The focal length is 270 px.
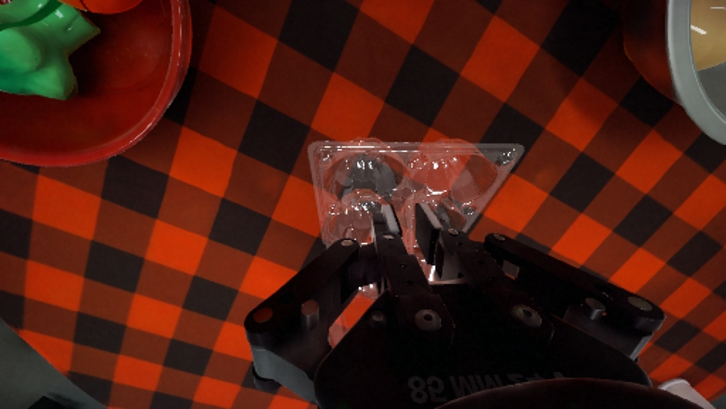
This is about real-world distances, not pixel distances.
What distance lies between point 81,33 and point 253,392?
336 millimetres

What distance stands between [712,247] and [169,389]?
56.7 centimetres

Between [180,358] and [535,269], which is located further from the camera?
[180,358]

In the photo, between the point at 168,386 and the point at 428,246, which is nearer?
the point at 428,246

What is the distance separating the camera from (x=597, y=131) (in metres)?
0.211

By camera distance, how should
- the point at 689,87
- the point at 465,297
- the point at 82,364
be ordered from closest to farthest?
the point at 465,297 → the point at 689,87 → the point at 82,364

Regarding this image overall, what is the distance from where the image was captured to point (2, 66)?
129mm

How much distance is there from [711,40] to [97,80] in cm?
36.8

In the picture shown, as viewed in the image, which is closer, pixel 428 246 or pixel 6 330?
pixel 428 246

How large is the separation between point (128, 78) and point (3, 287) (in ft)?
0.722

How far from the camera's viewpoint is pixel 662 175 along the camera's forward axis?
22.9cm

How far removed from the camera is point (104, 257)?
0.224 meters

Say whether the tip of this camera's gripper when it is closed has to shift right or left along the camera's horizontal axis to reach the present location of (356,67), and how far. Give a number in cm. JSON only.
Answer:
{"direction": "left", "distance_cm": 2.9}

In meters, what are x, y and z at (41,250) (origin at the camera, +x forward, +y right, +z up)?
(0.218, -0.259, -0.037)

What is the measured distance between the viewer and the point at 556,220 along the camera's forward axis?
9.41 inches

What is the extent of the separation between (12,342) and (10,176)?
5.604 ft

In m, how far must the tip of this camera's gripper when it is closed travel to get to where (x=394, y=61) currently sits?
0.107

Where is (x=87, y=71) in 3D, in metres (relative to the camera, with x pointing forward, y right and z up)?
(0.173, -0.177, 0.085)

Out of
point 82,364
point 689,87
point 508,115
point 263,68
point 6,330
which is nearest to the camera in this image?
point 689,87

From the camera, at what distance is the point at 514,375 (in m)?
0.065

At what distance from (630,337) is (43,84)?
0.905 ft

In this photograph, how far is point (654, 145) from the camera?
219 mm

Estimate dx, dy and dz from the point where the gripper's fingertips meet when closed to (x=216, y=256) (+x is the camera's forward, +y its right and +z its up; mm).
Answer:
(58, -150, -35)

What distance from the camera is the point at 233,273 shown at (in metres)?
0.237

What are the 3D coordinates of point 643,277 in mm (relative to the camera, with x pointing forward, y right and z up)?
(271, 281, -73)

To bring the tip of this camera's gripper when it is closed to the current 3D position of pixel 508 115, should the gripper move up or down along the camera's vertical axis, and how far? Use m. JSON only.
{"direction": "up", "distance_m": 0.075}

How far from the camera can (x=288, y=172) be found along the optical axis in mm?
207
